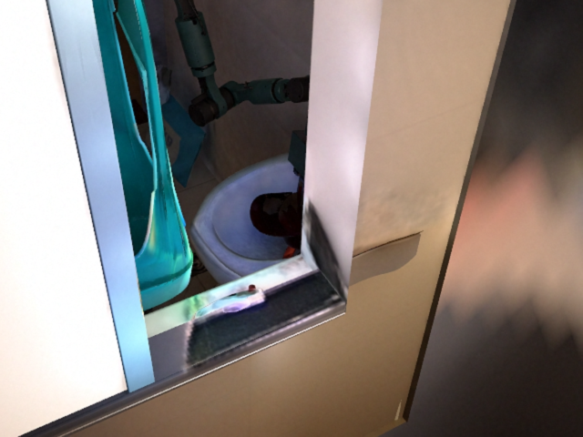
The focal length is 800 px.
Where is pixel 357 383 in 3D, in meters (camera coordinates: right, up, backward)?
(0.167, -0.419, -2.032)

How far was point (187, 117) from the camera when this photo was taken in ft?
9.722

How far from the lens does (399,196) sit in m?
1.583

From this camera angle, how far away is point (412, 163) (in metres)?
1.534

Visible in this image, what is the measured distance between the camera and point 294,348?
175.4 centimetres

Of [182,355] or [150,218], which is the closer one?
[150,218]

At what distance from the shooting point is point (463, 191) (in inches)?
66.46

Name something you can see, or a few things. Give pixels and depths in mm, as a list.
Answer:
- dark red cap [273, 223]: 1808 mm

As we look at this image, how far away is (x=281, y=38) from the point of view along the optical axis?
85.54 inches

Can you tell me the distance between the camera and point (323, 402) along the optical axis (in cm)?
200.7

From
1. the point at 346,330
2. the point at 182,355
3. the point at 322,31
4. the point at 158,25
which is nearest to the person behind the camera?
the point at 322,31

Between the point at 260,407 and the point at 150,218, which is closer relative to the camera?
the point at 150,218

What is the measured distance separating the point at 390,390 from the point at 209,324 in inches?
36.71

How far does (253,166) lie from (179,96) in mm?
1229

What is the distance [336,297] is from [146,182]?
0.388m

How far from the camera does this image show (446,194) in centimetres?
167.3

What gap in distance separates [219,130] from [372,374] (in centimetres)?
114.8

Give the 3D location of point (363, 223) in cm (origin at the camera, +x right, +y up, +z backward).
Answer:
(14.1, -1.0, -157.6)
